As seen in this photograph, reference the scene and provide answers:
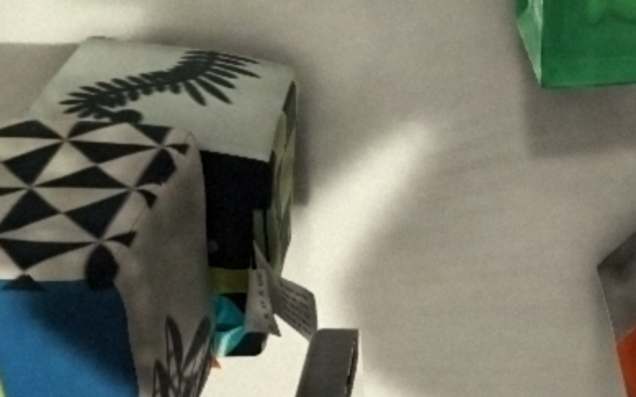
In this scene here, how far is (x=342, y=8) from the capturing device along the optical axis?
14.33 inches

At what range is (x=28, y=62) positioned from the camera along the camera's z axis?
0.39 m

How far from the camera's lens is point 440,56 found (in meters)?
0.37

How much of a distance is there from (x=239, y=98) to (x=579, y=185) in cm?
13.2

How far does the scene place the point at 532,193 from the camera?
1.278 ft

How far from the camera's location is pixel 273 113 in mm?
331

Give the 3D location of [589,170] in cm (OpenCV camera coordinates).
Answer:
(9.8, -1.0, 38.3)

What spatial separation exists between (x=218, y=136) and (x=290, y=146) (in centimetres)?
5.1

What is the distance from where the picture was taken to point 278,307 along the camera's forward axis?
1.029 feet

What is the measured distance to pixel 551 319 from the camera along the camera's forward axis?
1.361 feet

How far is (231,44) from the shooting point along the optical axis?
1.228ft

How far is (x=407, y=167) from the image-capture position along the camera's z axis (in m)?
0.39

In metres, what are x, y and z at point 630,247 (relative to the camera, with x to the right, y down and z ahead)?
(0.116, 0.018, 0.391)

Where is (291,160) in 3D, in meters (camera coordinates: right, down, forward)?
(-0.009, -0.013, 0.369)
